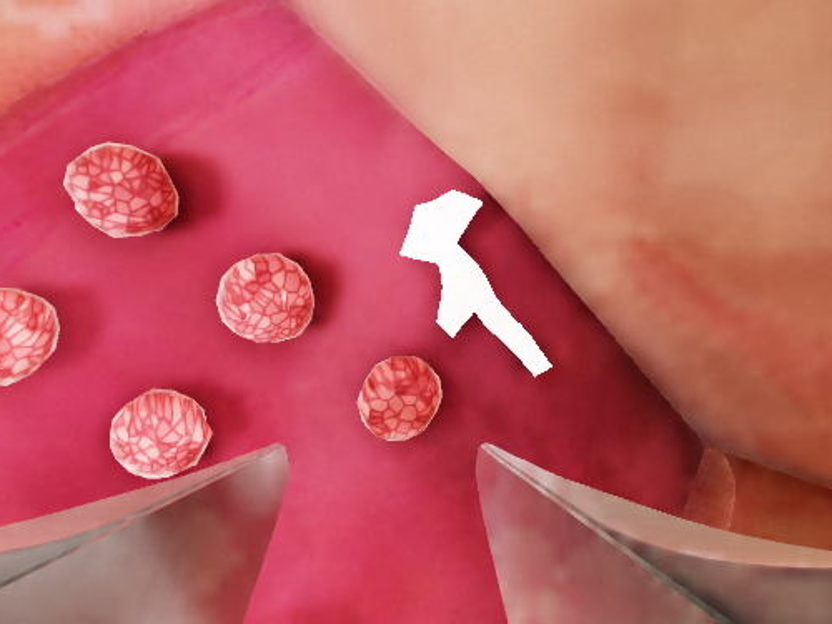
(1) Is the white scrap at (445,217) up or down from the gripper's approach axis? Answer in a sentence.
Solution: For pointing at the white scrap at (445,217), the required vertical shift in the tool frame is up.
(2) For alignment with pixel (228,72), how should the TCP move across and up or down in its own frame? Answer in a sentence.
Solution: In gripper coordinates, pointing the fingers straight at pixel (228,72) calls for a shift of 2.1 inches left and 3.6 inches up.
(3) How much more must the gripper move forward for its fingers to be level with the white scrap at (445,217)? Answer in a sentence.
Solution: The white scrap at (445,217) lies ahead of the gripper tips, along the gripper axis, by 2.0 inches.
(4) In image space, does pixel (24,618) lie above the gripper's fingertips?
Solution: No.
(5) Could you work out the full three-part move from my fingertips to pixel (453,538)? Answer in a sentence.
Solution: Getting the fingertips onto pixel (453,538) requires moving 1.0 inches right, 2.5 inches down and 0.5 inches forward.
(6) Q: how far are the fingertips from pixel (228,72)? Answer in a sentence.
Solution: Pixel (228,72) sits 5.3 inches from the gripper's fingertips.
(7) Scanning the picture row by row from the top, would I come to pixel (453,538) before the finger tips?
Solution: No.
